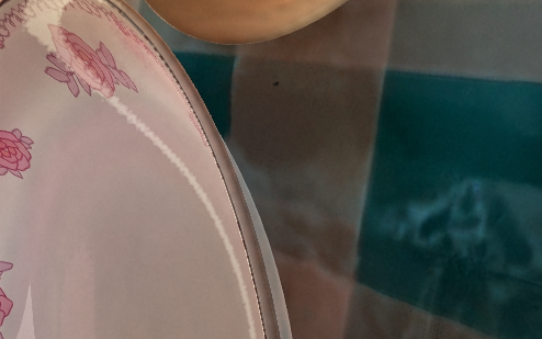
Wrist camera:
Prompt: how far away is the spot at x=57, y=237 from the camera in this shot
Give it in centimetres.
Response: I'd say 20.8 centimetres.

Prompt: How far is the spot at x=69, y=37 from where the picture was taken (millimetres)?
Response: I'd say 160 millimetres.

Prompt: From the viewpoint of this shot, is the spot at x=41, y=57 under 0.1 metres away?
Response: No

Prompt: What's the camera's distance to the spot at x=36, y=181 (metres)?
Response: That's 0.206 metres.

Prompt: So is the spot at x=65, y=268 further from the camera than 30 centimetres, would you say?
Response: No

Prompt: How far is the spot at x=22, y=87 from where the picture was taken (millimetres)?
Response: Around 187 millimetres.

